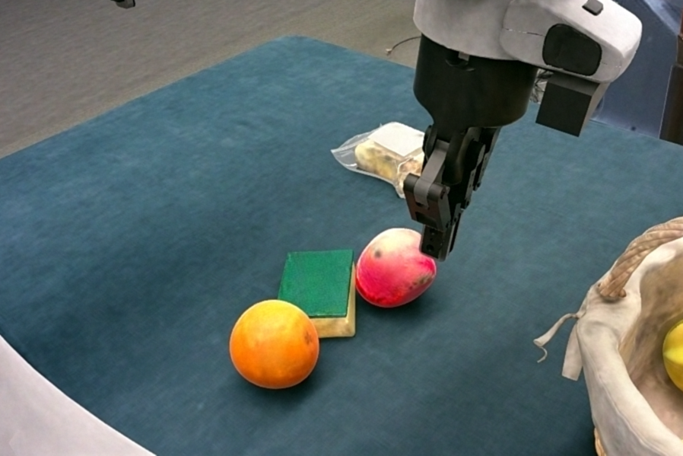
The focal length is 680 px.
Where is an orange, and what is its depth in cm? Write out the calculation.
Pixel: (269, 330)
Edges: (235, 325), (314, 364)
Span in pixels = √((314 - 235)² + (364 - 325)²) = 88 px
True span ≈ 7.5 cm
Distance from the camera = focal length · true span / span in pixels = 680 · 7.5 / 88 = 58.0 cm
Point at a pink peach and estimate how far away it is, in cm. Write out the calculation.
Pixel: (385, 277)
Edges: (376, 236), (409, 302)
Span in pixels = √((409 - 376)² + (302 - 236)²) = 74 px
True span ≈ 7.0 cm
Distance from the camera = focal length · true span / span in pixels = 680 · 7.0 / 74 = 64.3 cm
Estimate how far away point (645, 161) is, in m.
0.840
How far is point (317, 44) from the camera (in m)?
1.240
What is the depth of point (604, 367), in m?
0.421
